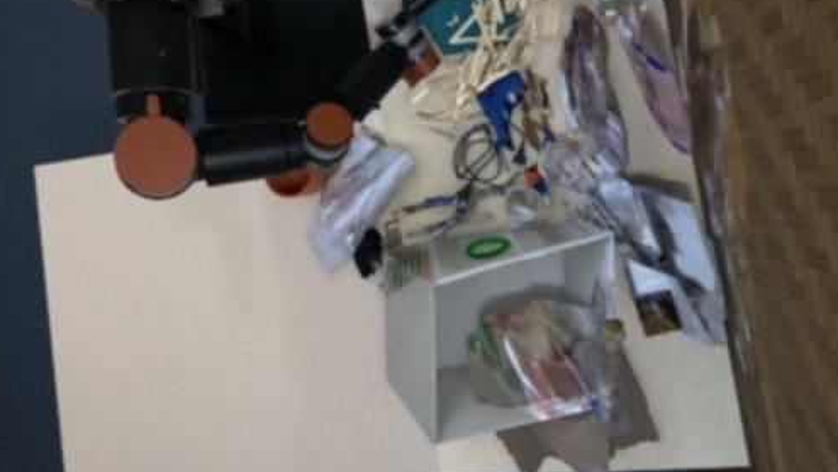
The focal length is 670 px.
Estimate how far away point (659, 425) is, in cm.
133.7
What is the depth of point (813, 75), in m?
0.720
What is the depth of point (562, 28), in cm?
139.4
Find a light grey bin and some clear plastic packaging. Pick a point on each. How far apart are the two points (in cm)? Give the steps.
Light grey bin: pixel (552, 323), depth ≈ 127.6 cm
Clear plastic packaging: pixel (587, 72), depth ≈ 120.8 cm
Gap in the image plane ≈ 46.8 cm
Depth gap = 127.6 − 120.8 = 6.8 cm
Distance = √(gap in the image plane² + depth gap²) = √(46.8² + 6.8²) = 47.3 cm
